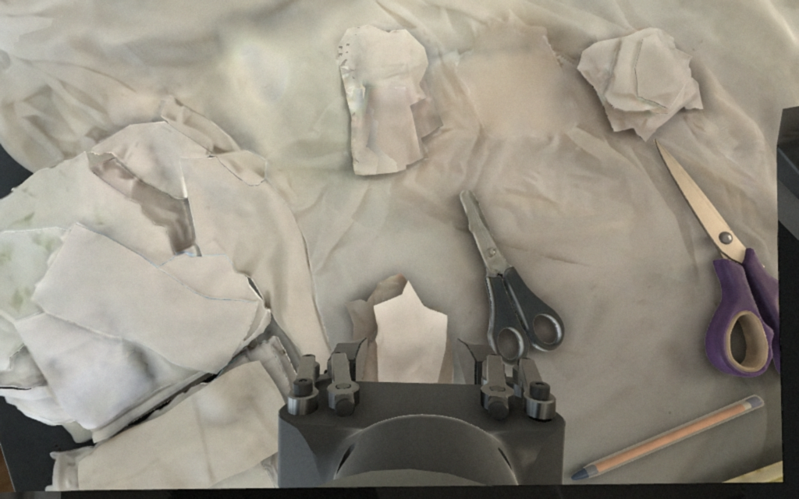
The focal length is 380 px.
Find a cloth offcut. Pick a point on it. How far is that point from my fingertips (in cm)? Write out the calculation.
Where the fingertips would meet: pixel (411, 343), depth ≈ 23.9 cm
Cloth offcut: pixel (108, 272), depth ≈ 21.5 cm
Forward = object depth - fingertip depth = 21.5 - 23.9 = -2.4 cm
Right of the fingertips ≈ -17.4 cm
Down from the fingertips ≈ -4.6 cm
Total distance = sqrt(forward^2 + right^2 + down^2) = sqrt((-2.4)^2 + (-17.4)^2 + (-4.6)^2) = 18.2 cm
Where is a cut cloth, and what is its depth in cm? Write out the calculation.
Pixel: (373, 144)
Edges: (379, 88), (388, 172)
Size in the image = sqrt((388 - 379)^2 + (172 - 88)^2) = 84 px
True size ≈ 6.3 cm
Depth = focal length * true size / size in the image = 380 * 6.3 / 84 = 28.5 cm
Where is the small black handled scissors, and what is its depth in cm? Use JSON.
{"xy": [480, 228], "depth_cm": 28.0}
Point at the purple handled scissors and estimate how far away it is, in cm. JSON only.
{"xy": [744, 288], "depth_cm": 26.3}
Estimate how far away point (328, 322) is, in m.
0.276
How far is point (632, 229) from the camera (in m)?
0.285
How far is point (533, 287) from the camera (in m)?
0.279
